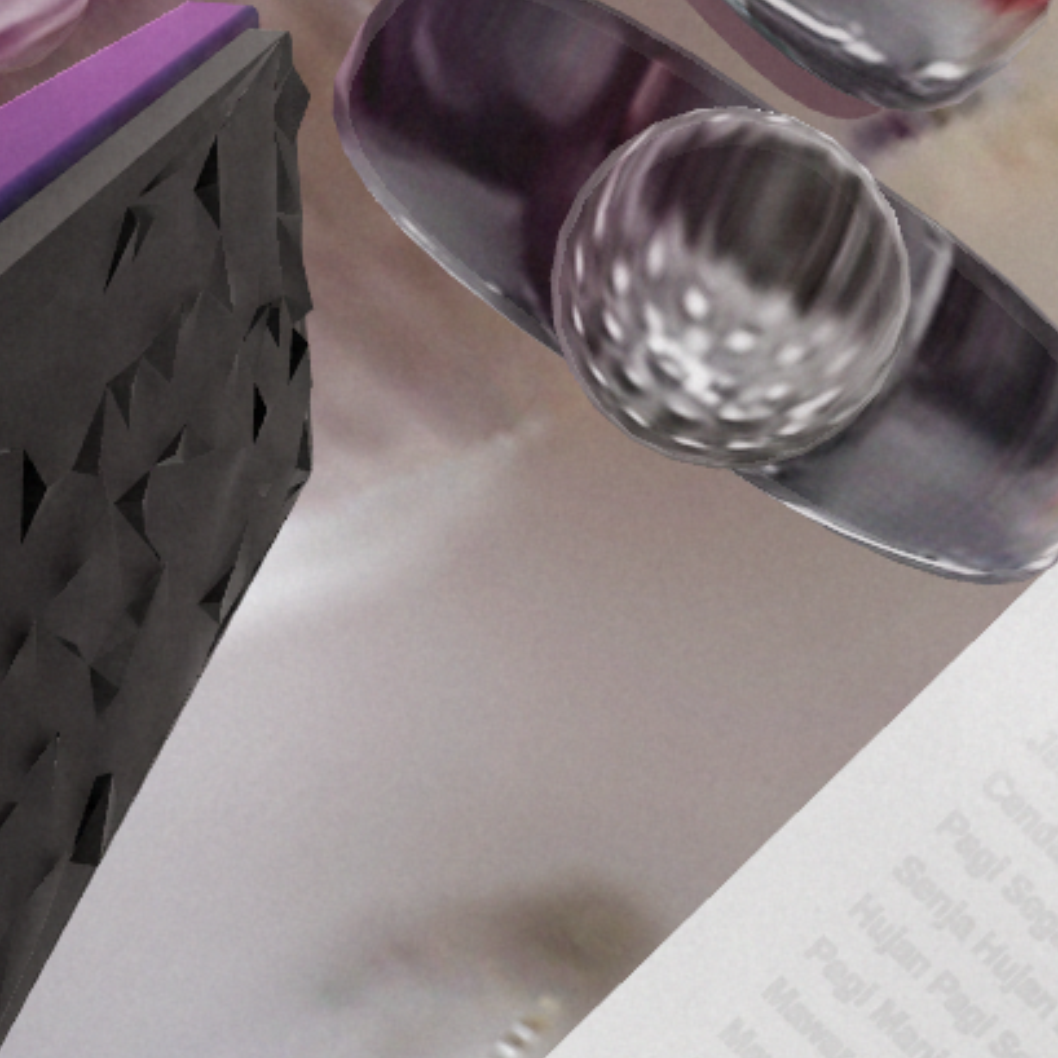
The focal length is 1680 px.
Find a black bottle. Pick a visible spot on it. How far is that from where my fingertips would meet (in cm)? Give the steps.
Where the fingertips would meet: pixel (706, 290), depth ≈ 9.1 cm
Black bottle: pixel (911, 446), depth ≈ 13.1 cm
Ahead = object depth - fingertip depth = 13.1 - 9.1 = 4.0 cm
Right of the fingertips ≈ 1.6 cm
Down from the fingertips ≈ 0.8 cm
Straight-line distance = √(ahead² + right² + down²) = √(4.0² + 1.6² + 0.8²) = 4.4 cm
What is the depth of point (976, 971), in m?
0.228
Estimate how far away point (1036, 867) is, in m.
0.225
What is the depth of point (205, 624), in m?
0.077
